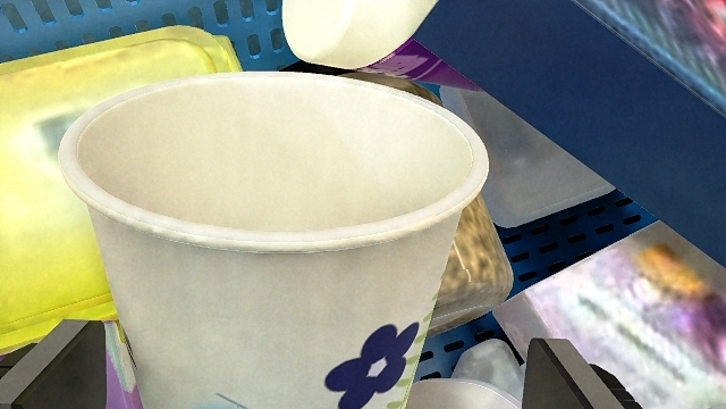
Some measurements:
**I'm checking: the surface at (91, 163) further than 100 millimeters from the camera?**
yep

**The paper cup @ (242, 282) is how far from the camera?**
around 106 millimeters

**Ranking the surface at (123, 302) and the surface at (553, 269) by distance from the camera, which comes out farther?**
the surface at (553, 269)

